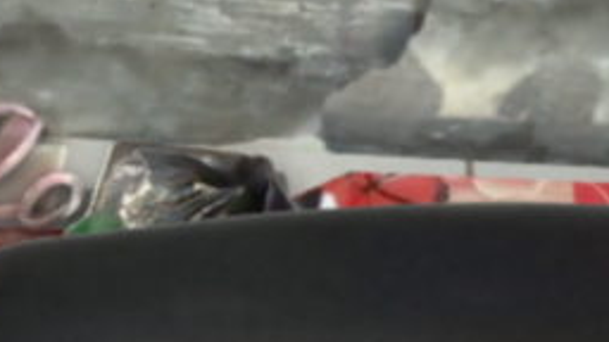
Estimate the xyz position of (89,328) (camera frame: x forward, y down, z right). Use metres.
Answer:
(0.328, 0.058, -0.079)

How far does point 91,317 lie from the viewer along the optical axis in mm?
332

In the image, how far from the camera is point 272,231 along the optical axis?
348 millimetres

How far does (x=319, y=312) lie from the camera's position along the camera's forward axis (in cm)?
30.8

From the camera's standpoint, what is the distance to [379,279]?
315 mm

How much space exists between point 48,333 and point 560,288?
183 millimetres

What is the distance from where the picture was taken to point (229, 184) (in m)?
0.591

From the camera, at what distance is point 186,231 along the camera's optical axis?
0.361 m

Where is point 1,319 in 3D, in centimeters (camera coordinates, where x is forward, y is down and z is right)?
(34.4, 5.7, -11.7)

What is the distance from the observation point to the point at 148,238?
0.362m

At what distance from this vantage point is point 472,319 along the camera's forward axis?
29.6cm

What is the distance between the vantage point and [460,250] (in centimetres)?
32.1

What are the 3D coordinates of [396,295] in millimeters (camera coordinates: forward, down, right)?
(308, 42, 31)
